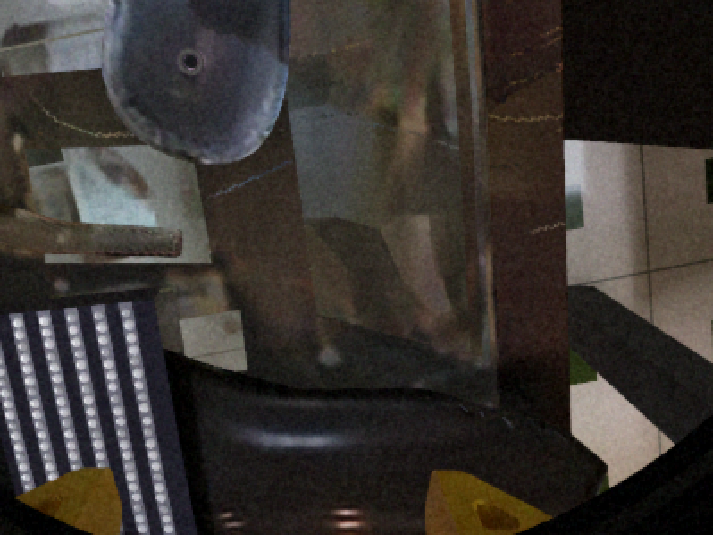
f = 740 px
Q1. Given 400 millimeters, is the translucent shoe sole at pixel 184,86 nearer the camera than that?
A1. Yes.

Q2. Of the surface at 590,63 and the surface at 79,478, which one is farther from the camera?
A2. The surface at 590,63.

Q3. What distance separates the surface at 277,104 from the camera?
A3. 220 millimeters.

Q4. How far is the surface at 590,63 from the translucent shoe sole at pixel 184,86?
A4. 291 millimeters.

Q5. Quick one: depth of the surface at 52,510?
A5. 100 millimeters.

